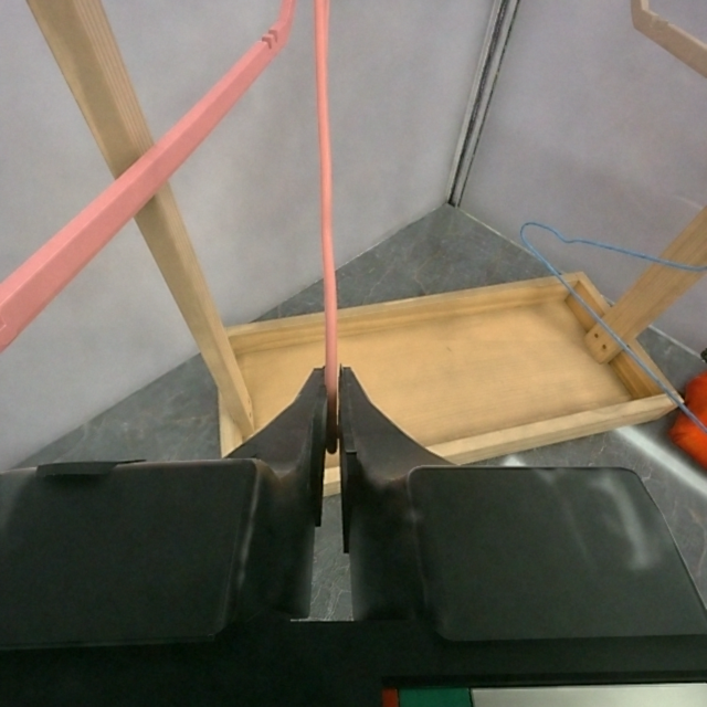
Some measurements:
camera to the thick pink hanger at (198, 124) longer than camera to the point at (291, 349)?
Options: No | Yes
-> No
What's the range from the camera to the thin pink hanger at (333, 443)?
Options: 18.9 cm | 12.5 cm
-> 12.5 cm
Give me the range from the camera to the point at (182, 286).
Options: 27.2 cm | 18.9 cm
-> 27.2 cm
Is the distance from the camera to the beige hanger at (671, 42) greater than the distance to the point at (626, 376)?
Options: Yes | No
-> No
